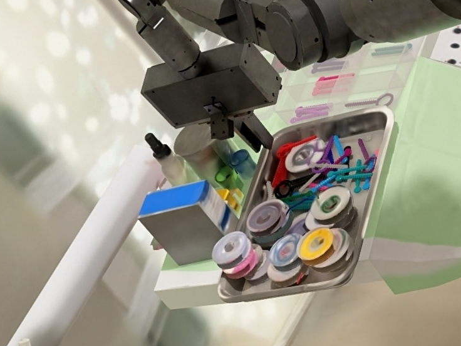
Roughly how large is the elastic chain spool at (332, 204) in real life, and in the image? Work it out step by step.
Physical size ≈ 5.8 cm
Edge pixels: (311, 215), (352, 194)
Size in the image = √((352 - 311)² + (215 - 194)²) = 46 px
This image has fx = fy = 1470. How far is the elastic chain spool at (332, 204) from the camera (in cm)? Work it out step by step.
Distance from the camera = focal length × physical size / size in the image = 1470 × 5.8 / 46 = 185.3 cm
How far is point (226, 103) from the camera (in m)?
1.926
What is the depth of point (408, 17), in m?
1.377
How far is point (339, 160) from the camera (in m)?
1.985
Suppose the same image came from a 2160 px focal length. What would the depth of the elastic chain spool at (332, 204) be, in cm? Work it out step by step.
Distance from the camera = focal length × physical size / size in the image = 2160 × 5.8 / 46 = 272.3 cm
